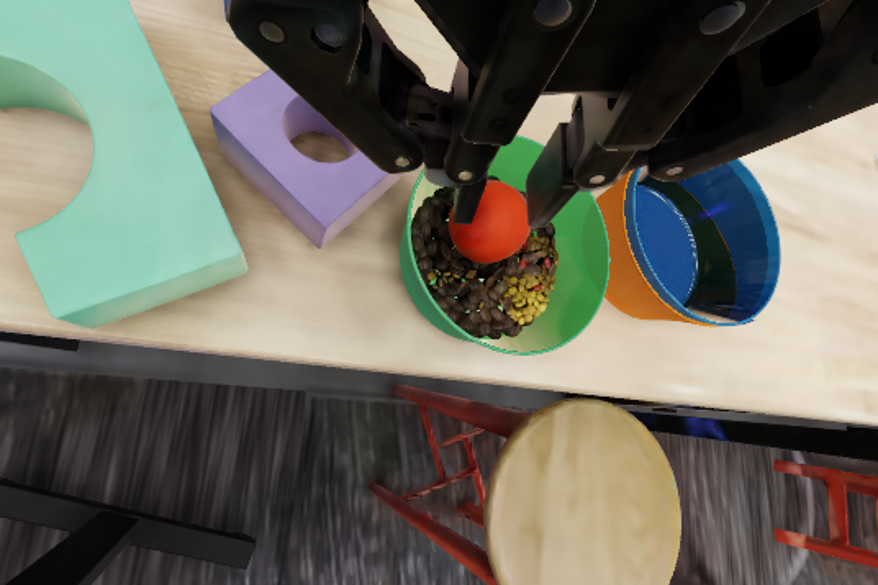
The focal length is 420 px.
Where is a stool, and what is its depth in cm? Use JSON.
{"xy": [616, 515], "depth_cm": 61.7}
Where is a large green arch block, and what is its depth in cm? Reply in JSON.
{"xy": [77, 7], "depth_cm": 18.2}
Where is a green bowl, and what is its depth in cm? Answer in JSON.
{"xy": [590, 251], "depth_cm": 24.2}
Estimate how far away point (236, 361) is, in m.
1.123
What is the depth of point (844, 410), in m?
0.347
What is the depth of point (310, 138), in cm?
24.5
